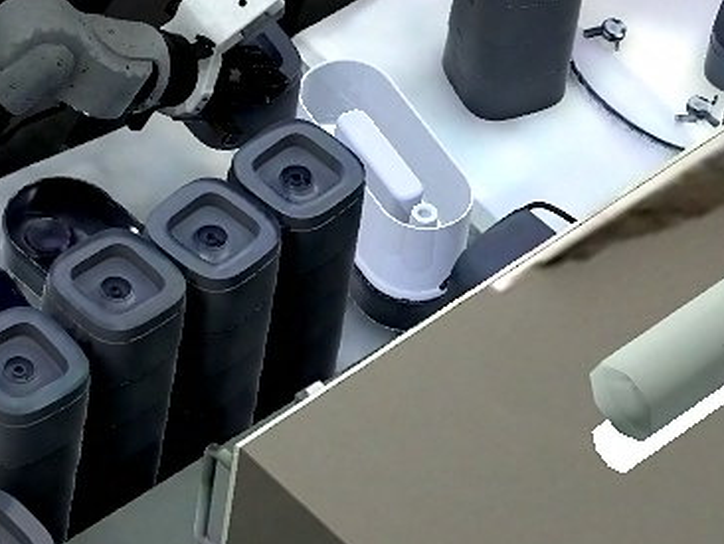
A string stretched from the surface at (560, 297) to the tapered segmented column at pixel (186, 386) would measure 0.26 meters.
Relative to the camera, the tapered segmented column at pixel (186, 386) sits at a depth of 3.96 meters.
The distance between the lens and the surface at (236, 46) is 4.05 meters.
The distance between the lens and the surface at (204, 442) is 4.00 meters.
Measured in 3D, the distance from the surface at (145, 422) to the surface at (586, 0) is 0.65 meters.
In this image, the depth of the surface at (560, 297) is roughly 3.87 meters.
